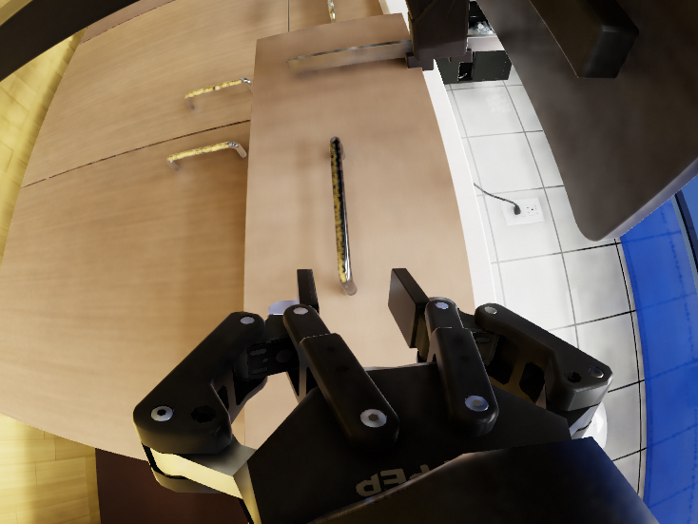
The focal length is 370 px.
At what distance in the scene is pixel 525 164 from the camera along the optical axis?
1.01 meters

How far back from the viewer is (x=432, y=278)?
0.768 ft

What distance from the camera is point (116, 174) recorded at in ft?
1.53

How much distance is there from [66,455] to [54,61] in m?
1.03

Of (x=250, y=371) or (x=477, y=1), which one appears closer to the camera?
(x=250, y=371)

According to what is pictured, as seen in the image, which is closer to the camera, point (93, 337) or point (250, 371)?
point (250, 371)

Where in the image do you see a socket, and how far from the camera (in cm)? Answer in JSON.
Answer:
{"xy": [534, 215], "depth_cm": 96.2}

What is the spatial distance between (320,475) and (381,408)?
20 mm

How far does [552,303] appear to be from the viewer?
35.19 inches

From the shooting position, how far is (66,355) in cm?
39.4

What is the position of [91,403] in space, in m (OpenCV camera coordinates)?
(-0.324, 0.193, 0.370)

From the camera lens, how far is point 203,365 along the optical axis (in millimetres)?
92

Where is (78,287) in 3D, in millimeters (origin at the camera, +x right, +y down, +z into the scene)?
(-379, 44, 421)

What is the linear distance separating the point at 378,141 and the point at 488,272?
0.16 m

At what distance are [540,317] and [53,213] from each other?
43.72 inches

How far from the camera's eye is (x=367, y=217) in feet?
0.83

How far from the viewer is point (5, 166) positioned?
1.736 ft

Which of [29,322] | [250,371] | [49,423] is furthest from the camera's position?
[29,322]
